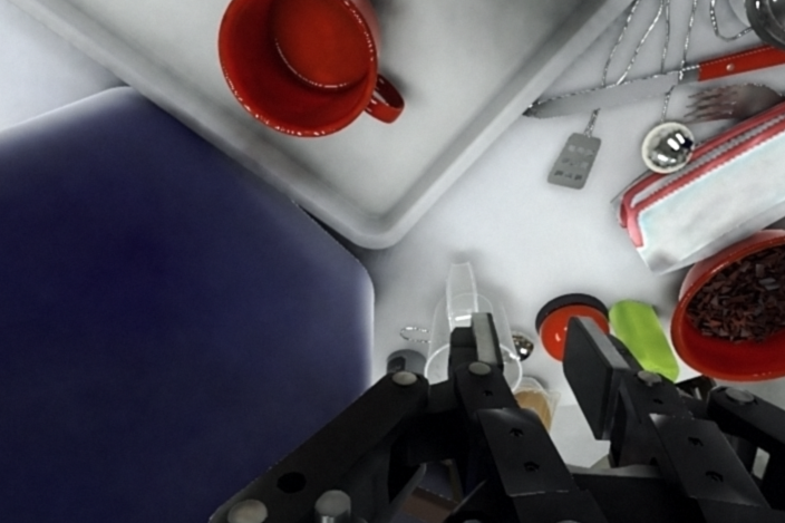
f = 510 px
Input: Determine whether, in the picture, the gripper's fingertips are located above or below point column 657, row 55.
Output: below
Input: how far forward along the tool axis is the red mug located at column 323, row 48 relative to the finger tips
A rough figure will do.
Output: 0.23 meters
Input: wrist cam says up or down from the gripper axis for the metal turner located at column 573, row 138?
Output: up
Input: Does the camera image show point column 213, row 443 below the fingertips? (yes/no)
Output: yes
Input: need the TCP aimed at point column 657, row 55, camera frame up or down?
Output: up
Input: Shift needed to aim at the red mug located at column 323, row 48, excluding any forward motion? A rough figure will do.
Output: 0.11 meters left and 0.11 meters up
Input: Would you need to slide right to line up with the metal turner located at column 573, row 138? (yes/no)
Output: yes
